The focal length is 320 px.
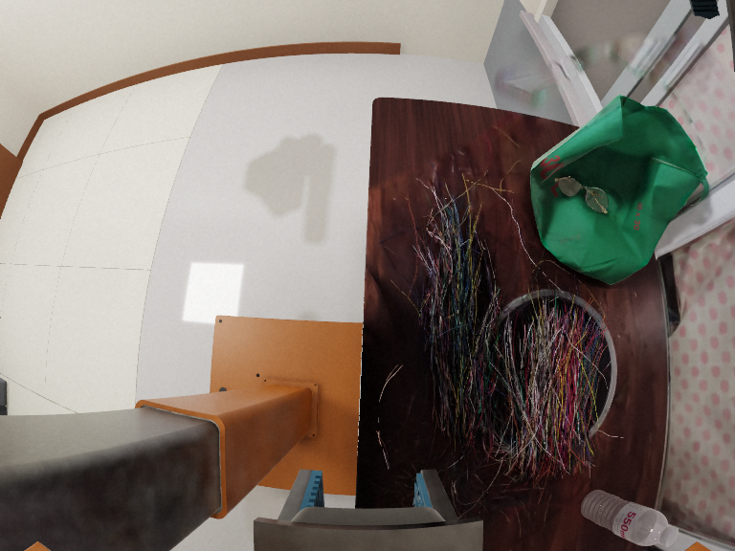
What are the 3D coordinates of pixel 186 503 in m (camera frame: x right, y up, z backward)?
(-0.177, -0.223, -0.225)

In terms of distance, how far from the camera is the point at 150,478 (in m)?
0.184

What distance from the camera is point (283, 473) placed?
860 mm

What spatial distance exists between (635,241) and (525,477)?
1.604ft

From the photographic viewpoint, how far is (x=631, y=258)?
47.6cm

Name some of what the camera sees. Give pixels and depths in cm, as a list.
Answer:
- green bag [653,148]: 40.9 cm
- clear water bottle [634,522]: 26.9 cm

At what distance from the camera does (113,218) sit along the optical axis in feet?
4.605

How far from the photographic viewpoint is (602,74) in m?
0.715

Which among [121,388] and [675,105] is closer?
[675,105]

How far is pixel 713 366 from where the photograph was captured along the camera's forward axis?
0.383 m

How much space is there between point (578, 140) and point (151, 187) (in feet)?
6.117

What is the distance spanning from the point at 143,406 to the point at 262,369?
0.639 meters

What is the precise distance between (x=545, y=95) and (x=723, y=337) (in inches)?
43.64

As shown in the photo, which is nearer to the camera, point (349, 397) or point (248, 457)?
point (248, 457)

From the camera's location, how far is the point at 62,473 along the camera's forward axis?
0.332 ft

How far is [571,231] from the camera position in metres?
0.521

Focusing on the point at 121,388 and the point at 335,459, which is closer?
the point at 335,459

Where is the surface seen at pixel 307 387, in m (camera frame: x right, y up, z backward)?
(-0.180, -0.338, -0.919)
